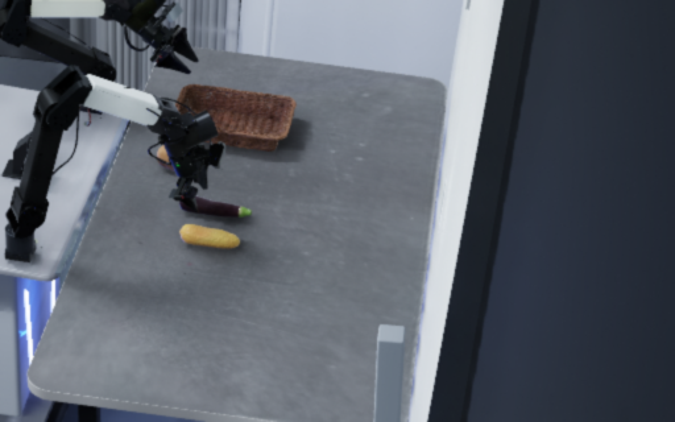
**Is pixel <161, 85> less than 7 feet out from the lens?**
No.

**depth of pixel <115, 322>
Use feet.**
10.9 feet.

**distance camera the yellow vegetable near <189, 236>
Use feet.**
11.6 feet.

